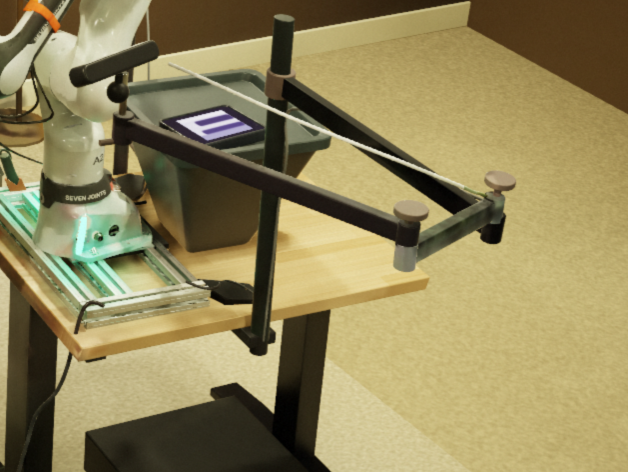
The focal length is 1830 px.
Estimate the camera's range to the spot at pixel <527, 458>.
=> 4.3 meters
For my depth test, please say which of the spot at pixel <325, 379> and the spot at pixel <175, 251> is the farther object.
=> The spot at pixel <325, 379>
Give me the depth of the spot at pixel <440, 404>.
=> 4.5 meters
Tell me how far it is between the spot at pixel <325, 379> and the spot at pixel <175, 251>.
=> 1.1 meters
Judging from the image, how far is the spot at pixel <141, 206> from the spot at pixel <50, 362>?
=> 0.4 meters
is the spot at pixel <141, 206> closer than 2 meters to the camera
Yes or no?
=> No
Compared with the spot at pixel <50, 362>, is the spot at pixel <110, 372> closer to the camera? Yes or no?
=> No
